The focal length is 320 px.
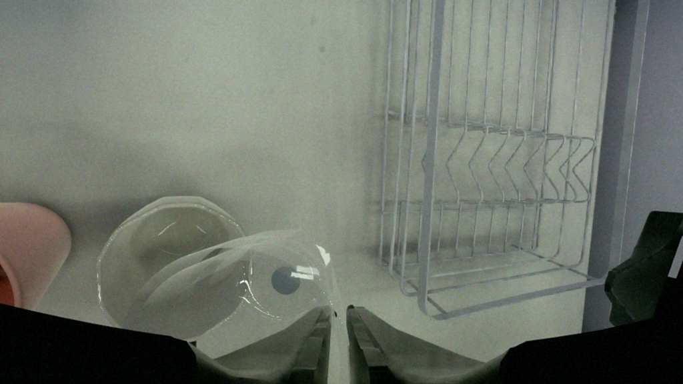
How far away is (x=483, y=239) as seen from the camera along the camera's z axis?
18.22 inches

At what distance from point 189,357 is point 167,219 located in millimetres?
293

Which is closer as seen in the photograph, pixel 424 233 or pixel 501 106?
pixel 424 233

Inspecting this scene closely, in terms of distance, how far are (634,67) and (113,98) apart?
0.551 metres

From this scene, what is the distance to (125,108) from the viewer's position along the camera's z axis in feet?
0.863

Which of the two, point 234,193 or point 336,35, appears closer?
point 234,193

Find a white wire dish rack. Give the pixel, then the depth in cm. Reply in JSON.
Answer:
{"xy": [617, 229], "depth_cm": 40.1}

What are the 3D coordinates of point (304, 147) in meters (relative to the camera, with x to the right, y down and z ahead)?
(-0.038, -0.046, 0.333)

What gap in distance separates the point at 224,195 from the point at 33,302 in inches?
6.13

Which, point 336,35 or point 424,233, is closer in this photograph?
point 424,233

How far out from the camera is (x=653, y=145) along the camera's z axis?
0.551 metres

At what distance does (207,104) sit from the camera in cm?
29.0

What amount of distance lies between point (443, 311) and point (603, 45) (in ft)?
1.846

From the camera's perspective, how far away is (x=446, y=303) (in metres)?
0.442

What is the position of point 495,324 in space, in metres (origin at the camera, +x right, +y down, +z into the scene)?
(0.234, 0.201, 0.491)

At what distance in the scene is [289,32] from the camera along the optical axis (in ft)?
1.036

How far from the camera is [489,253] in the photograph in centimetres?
43.4

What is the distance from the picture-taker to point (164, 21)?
0.884ft
